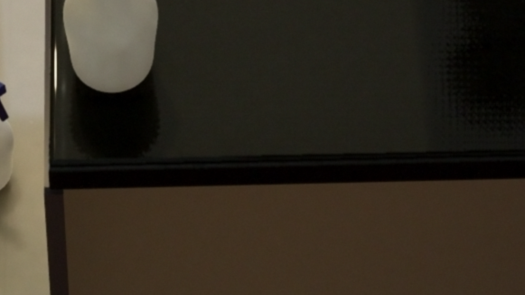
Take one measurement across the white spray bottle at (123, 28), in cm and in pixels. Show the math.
Physical size ~ 8.3 cm
Endpoints: (65, 28), (156, 28)
Size in the image = 156 - 65 = 91 px
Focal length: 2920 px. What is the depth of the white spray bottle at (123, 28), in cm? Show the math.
Distance from the camera = focal length * physical size / size in the image = 2920 * 8.3 / 91 = 266.3 cm
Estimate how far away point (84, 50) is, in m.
2.676
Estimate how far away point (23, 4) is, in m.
4.015
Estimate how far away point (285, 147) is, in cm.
268.3
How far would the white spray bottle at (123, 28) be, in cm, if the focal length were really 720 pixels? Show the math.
Distance from the camera = focal length * physical size / size in the image = 720 * 8.3 / 91 = 65.7 cm
